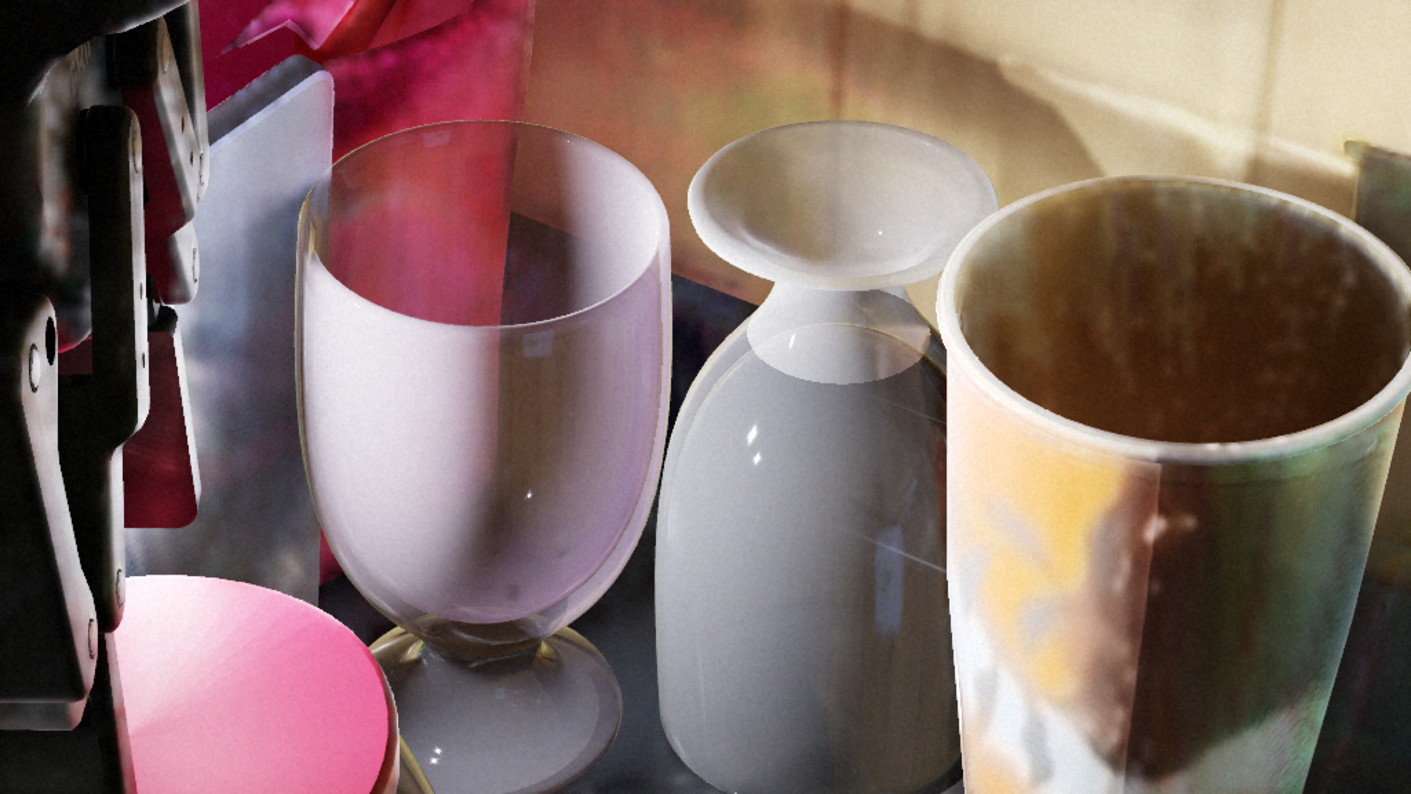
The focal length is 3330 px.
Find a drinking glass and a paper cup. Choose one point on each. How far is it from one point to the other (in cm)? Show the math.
Drinking glass: pixel (474, 343), depth ≈ 57.4 cm
Paper cup: pixel (1207, 586), depth ≈ 56.1 cm
Gap across the image ≈ 13.1 cm
Depth gap = 57.4 − 56.1 = 1.3 cm
Straight-line distance = √(gap across the image² + depth gap²) = √(13.1² + 1.3²) = 13.2 cm
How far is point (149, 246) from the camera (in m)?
0.481
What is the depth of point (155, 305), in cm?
49.8
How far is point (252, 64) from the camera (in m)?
0.716
